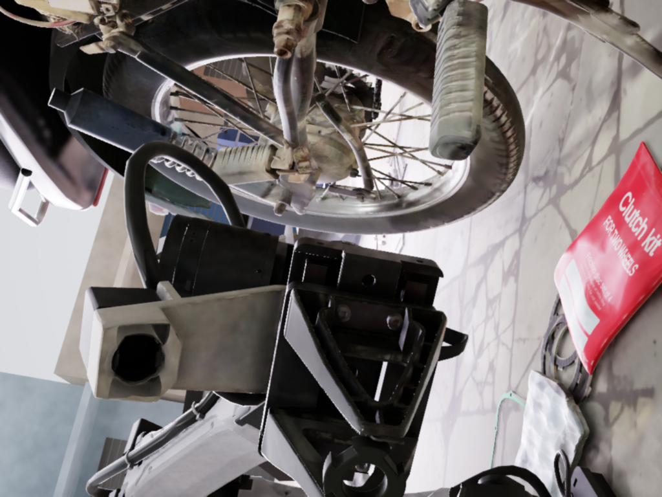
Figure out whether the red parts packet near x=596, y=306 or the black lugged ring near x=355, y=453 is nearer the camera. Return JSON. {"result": "black lugged ring"}
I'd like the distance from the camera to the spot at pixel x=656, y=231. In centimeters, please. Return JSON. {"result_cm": 61.8}
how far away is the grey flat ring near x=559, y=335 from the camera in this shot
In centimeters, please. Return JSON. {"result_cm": 80.8}
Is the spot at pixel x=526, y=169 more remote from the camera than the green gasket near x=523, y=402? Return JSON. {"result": true}
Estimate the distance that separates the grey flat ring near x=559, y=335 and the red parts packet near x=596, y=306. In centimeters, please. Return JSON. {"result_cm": 12.8}
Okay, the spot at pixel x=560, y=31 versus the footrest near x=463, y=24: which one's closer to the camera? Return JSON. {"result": "footrest near x=463, y=24"}
